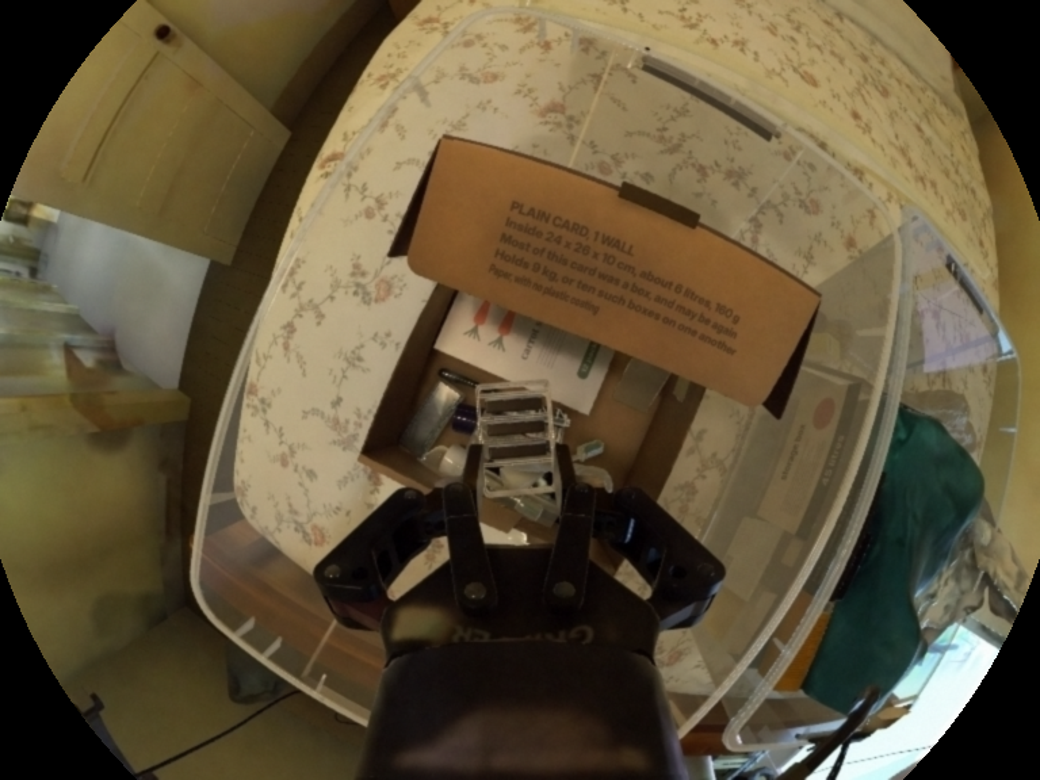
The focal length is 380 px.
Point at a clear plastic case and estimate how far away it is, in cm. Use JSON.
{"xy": [528, 425], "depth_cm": 19.6}
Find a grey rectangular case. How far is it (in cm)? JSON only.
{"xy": [434, 413], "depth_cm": 42.5}
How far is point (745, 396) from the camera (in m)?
0.23
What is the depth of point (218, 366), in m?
1.27
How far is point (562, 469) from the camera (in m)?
0.17
